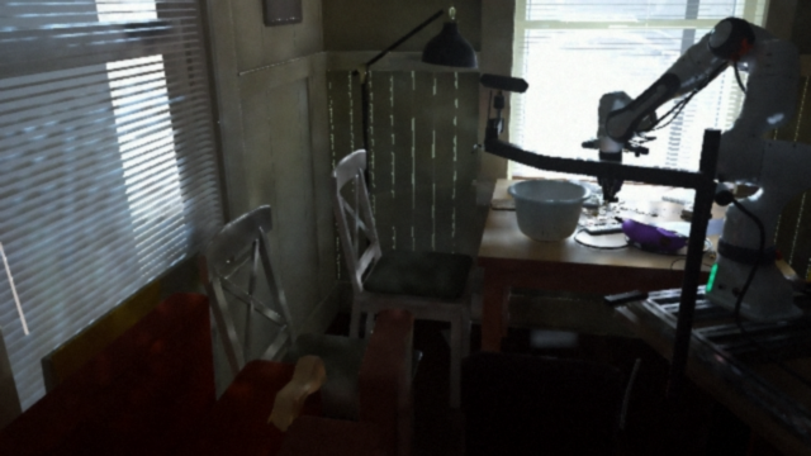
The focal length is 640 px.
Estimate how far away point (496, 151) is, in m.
1.459
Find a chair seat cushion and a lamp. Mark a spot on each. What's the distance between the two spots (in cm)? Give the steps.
Chair seat cushion: pixel (412, 278), depth ≈ 241.4 cm
Lamp: pixel (451, 50), depth ≈ 242.3 cm
Difference across the image ≈ 87.8 cm
Depth difference = 242.3 − 241.4 = 0.9 cm
Straight-line distance = √(difference across the image² + depth difference²) = √(87.8² + 0.9²) = 87.8 cm
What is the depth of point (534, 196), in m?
2.177
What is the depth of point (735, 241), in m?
1.508
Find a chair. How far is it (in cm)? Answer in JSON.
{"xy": [446, 309], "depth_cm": 233.2}
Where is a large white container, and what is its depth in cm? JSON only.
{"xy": [555, 194], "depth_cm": 216.8}
